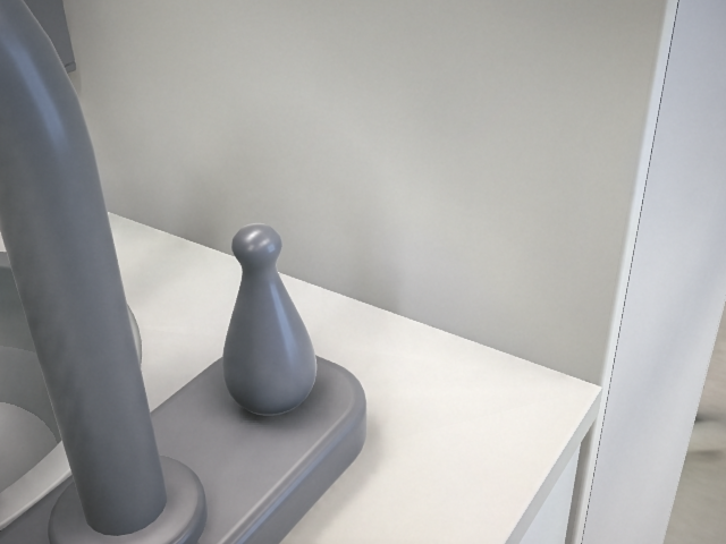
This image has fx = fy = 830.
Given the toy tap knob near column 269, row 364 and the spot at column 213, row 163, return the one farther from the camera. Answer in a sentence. The spot at column 213, row 163 sits farther back.
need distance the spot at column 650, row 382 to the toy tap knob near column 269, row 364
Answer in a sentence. I'd say 0.187 meters.
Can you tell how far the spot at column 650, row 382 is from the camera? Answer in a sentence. The camera is 0.332 meters from the spot at column 650, row 382.
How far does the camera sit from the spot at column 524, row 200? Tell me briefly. Roughly 0.236 meters.
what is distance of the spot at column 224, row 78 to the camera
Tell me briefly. 0.279 meters.
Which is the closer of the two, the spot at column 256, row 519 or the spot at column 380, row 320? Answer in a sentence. Pretty sure it's the spot at column 256, row 519.
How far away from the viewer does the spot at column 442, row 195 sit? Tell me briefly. Roughly 0.251 meters.
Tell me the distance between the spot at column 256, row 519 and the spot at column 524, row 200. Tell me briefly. 0.114 meters or so.
